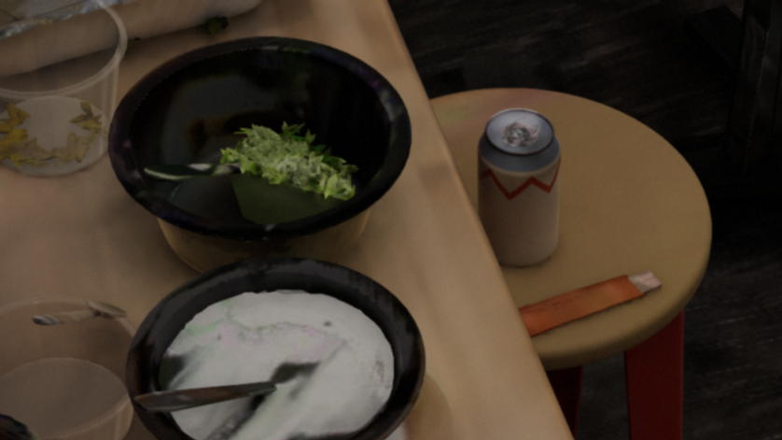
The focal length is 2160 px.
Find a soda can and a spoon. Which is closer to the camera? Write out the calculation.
Soda can: pixel (507, 220), depth ≈ 173.0 cm
Spoon: pixel (181, 398), depth ≈ 113.6 cm
Comparison: 113.6 < 173.0
Answer: spoon
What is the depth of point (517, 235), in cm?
174.0
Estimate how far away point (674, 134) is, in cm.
294.0
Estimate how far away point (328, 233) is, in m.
1.299
